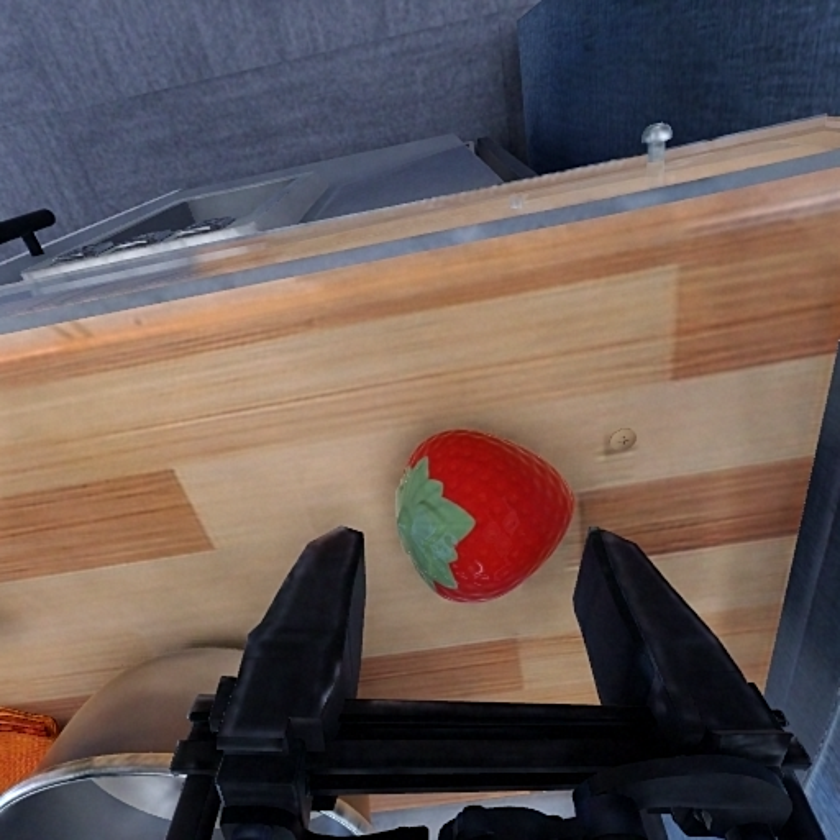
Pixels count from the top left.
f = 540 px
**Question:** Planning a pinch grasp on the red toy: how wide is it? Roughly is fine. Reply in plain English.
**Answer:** Around 4 cm, I'd say.

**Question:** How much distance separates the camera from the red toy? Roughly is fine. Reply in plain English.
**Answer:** It's 11 cm away.

